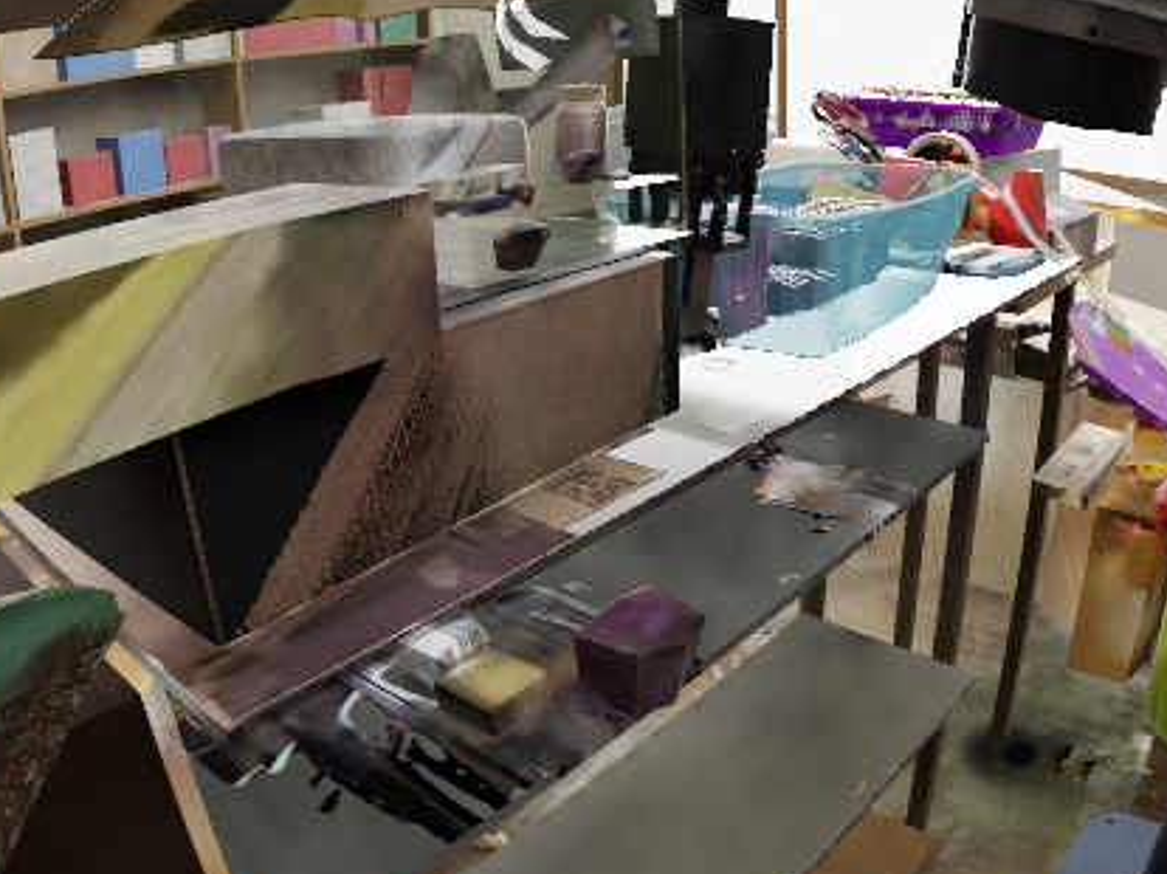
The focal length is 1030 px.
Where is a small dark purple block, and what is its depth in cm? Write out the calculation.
Pixel: (644, 630)
Edge pixels: (609, 707), (658, 589)
Apparent span = √((658 - 609)² + (707 - 589)²) = 128 px
Physical span ≈ 9.8 cm
Depth = focal length × physical span / apparent span = 1030 × 9.8 / 128 = 78.9 cm
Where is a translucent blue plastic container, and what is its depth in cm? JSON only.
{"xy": [782, 269], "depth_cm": 71.1}
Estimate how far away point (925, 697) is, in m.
1.332
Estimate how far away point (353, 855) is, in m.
0.614
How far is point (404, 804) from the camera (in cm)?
66.1
